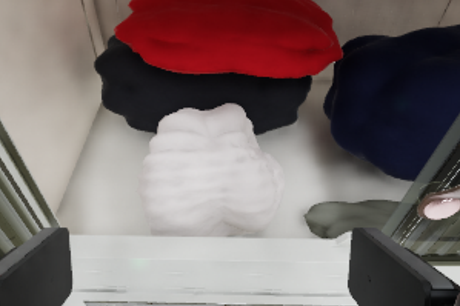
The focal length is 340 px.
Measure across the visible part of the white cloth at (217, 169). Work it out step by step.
True size ≈ 9.8 cm
Opposite edges: (141, 169), (283, 169)
Size in pixels = 283 - 141 = 142 px
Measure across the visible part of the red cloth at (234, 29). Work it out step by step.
True size ≈ 17.4 cm
Opposite edges: (120, 24), (335, 35)
Size in pixels = √((335 - 120)² + (35 - 24)²) = 215 px
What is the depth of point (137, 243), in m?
0.22
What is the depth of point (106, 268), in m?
0.22
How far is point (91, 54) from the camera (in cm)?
36.0
